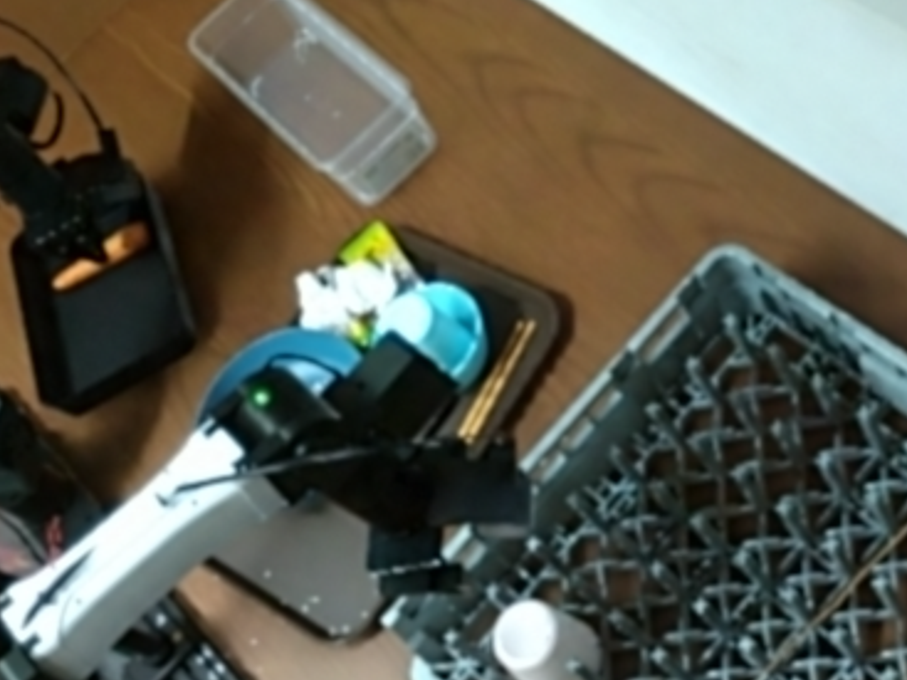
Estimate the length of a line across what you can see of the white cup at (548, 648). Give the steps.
Real size ≈ 7.2 cm
Edges: (519, 678), (576, 620)
Apparent size = √((576 - 519)² + (678 - 620)²) = 81 px
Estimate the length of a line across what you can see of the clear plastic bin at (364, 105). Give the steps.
Real size ≈ 13.7 cm
Edges: (276, 130), (360, 39)
Apparent size = √((360 - 276)² + (130 - 39)²) = 124 px
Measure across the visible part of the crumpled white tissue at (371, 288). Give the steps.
Real size ≈ 6.5 cm
Edges: (333, 291), (394, 287)
Apparent size = √((394 - 333)² + (291 - 287)²) = 61 px
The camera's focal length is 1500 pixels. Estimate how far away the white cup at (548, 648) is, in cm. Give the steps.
Distance = focal length × real size / apparent size = 1500 × 7.2 / 81 = 133.3 cm
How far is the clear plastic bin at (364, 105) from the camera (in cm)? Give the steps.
Distance = focal length × real size / apparent size = 1500 × 13.7 / 124 = 165.7 cm
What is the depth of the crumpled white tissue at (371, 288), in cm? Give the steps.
Distance = focal length × real size / apparent size = 1500 × 6.5 / 61 = 159.8 cm
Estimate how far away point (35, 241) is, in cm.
160.8
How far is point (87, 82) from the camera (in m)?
1.931
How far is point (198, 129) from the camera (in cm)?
182.4
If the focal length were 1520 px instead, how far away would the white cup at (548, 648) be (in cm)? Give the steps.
Distance = focal length × real size / apparent size = 1520 × 7.2 / 81 = 135.1 cm
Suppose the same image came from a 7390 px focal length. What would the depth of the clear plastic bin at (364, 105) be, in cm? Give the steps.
Distance = focal length × real size / apparent size = 7390 × 13.7 / 124 = 816.5 cm
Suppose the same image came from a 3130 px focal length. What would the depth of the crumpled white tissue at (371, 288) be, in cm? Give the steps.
Distance = focal length × real size / apparent size = 3130 × 6.5 / 61 = 333.5 cm
